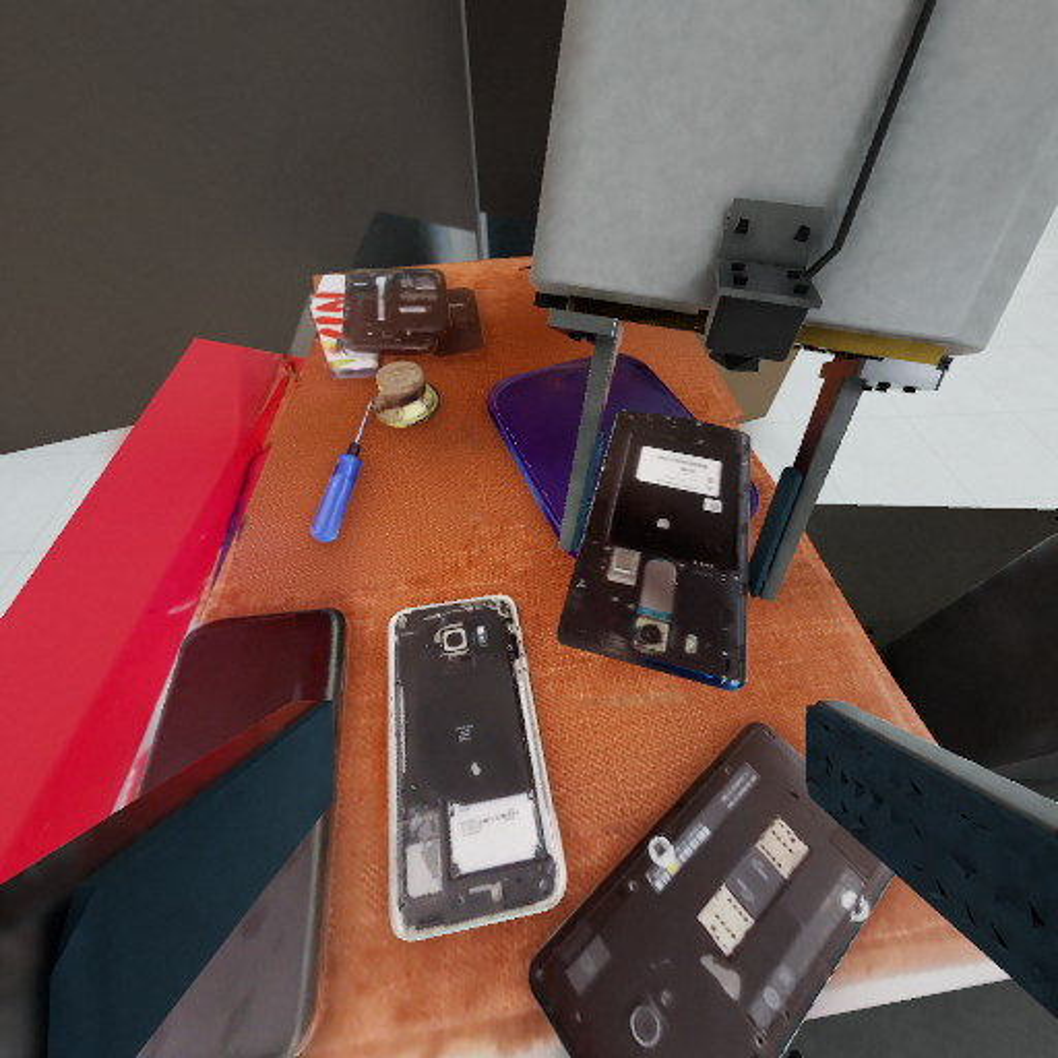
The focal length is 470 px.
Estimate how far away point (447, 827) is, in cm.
19.9
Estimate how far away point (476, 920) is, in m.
0.180
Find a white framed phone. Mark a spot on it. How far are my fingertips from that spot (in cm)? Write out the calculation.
Where the fingertips would meet: pixel (568, 749), depth ≈ 9.4 cm
White framed phone: pixel (439, 873), depth ≈ 19.0 cm
Forward = object depth − fingertip depth = 19.0 − 9.4 = 9.6 cm
Right of the fingertips ≈ -4.4 cm
Down from the fingertips ≈ 9.5 cm
Total distance = √(forward² + right² + down²) = √(9.6² + (-4.4)² + 9.5²) = 14.2 cm
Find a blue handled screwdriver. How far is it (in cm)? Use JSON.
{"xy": [335, 486], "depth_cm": 30.4}
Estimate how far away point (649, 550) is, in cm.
21.8
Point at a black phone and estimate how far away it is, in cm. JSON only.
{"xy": [676, 556], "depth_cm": 21.5}
